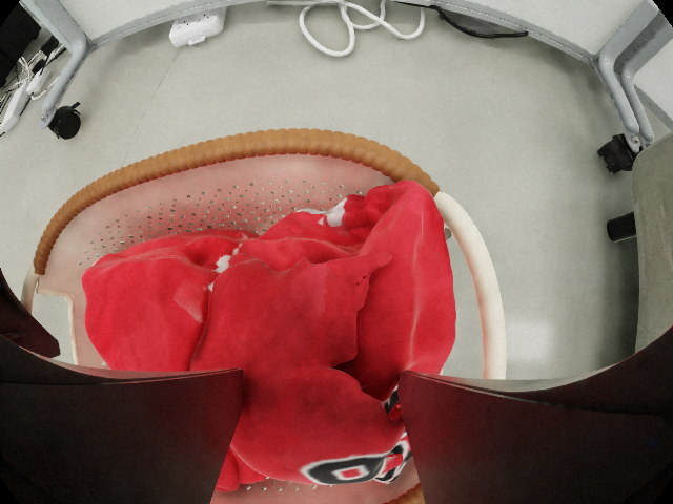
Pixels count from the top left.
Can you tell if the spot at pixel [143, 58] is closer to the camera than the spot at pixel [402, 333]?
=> No
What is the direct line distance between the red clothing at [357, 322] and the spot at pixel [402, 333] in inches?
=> 0.6
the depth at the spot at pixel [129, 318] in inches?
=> 4.0
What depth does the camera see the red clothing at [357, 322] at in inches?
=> 3.6
